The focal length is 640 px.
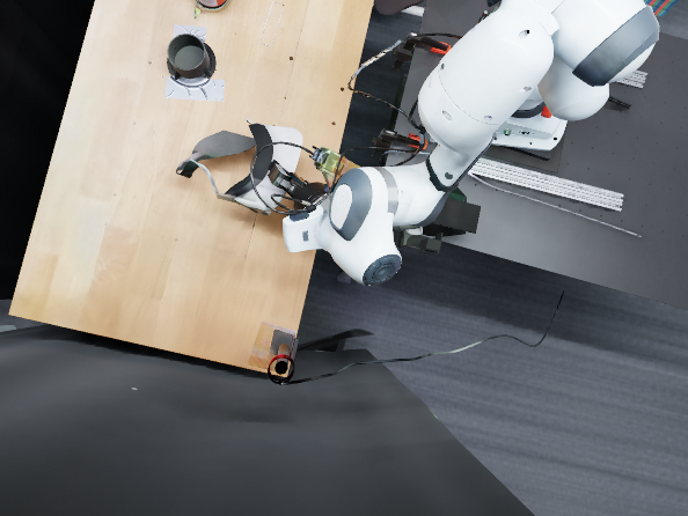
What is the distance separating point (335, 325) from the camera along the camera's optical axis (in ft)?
7.357

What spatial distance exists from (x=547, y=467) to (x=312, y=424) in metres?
1.556

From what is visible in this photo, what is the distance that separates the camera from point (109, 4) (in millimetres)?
1370

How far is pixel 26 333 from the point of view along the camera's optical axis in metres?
1.600

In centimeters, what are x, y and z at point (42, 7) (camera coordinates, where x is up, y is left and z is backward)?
(68.5, 82.4, -170.9)

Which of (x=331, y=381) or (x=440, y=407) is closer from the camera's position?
(x=331, y=381)

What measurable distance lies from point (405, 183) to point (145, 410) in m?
0.509

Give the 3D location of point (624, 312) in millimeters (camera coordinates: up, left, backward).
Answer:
(-198, -1020, -2333)

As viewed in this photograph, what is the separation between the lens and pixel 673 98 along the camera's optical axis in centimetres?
149.0

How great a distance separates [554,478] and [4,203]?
198.8cm

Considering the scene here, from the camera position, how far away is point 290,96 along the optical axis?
139.5 centimetres

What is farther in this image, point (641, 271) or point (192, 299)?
point (641, 271)

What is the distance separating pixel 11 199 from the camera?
1.772 metres

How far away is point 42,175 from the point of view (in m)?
1.900

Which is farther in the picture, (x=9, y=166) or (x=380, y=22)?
(x=380, y=22)

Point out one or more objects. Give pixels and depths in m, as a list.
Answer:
- headset (222, 147): 1.303 m
- jar (212, 0): 1.332 m
- black cup holder (192, 65): 1.376 m

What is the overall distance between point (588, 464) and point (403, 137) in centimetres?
153.6

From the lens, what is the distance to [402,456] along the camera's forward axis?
0.832 m
